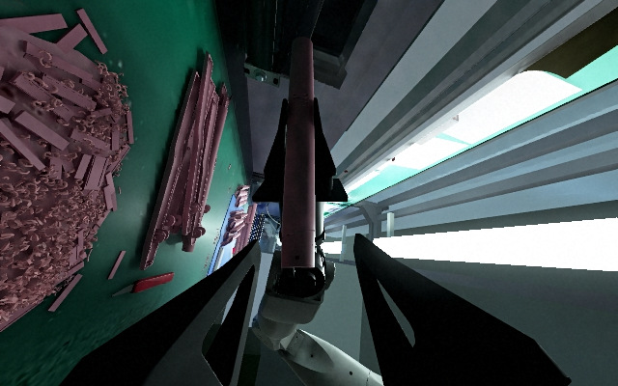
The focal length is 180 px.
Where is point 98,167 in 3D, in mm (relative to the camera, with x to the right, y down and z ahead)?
(-169, -21, 147)

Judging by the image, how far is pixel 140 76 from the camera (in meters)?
0.186

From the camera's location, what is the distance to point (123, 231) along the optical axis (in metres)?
0.212

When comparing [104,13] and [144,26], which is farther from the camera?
[144,26]

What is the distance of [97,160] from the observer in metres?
0.144

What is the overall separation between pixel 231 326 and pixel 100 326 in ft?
0.847

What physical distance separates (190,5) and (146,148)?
0.193 m

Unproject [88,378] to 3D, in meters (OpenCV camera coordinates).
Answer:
(-0.045, 0.038, 0.038)

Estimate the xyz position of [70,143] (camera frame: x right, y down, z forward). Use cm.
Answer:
(-16.9, -3.5, 13.0)

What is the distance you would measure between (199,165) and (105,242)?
15.9 centimetres

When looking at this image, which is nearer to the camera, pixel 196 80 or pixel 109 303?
pixel 109 303

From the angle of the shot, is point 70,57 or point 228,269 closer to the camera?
point 228,269

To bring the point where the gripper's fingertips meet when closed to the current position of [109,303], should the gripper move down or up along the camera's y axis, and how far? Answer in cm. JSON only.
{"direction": "down", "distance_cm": 9.9}

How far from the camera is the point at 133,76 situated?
17.8cm

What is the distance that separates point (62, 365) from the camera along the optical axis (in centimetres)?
17.6

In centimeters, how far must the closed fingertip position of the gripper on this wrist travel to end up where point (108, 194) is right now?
19.8

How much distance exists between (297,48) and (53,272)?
0.302 metres

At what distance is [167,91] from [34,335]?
0.848 ft

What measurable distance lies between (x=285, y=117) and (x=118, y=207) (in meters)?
0.204

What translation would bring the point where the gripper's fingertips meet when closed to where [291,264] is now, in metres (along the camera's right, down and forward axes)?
(-0.010, 0.016, 0.006)

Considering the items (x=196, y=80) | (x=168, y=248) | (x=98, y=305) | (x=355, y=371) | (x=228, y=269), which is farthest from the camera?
(x=355, y=371)

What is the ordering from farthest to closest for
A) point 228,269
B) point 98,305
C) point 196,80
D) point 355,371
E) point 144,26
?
point 355,371 > point 196,80 > point 98,305 > point 144,26 > point 228,269

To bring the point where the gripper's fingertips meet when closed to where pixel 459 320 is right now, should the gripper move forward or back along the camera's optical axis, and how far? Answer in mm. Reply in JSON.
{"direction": "back", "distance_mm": 69}

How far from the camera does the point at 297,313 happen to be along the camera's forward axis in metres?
0.294

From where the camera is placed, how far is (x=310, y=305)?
280mm

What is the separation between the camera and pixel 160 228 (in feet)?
0.885

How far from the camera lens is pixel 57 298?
0.506 feet
